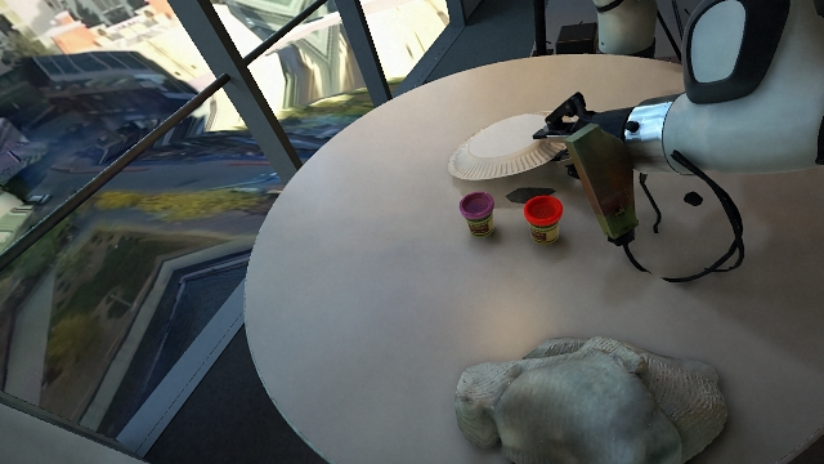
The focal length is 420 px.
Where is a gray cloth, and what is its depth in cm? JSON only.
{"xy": [590, 400], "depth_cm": 37.2}
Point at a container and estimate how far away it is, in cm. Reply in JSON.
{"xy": [477, 231], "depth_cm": 63.1}
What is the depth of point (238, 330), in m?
2.11
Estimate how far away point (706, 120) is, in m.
0.40
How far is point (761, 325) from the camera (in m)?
0.45
